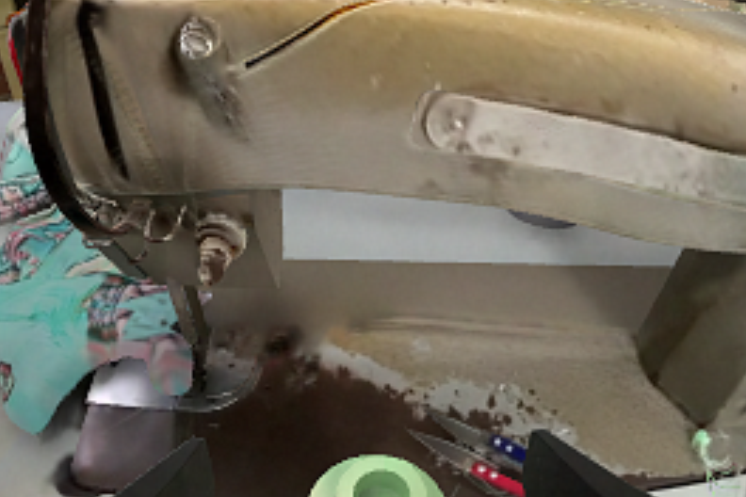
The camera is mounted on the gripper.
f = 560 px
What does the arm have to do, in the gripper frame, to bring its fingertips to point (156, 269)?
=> The hand-frame displacement from the fingertips to point (156, 269) is 9.5 cm left, 1.9 cm down and 14.1 cm forward.
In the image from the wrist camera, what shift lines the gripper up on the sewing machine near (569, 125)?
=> Needs 6.3 cm right and 5.6 cm up to point at the sewing machine near (569, 125).
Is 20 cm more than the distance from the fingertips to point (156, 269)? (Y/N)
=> Y
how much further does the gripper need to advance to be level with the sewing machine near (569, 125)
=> It's 7.7 cm.
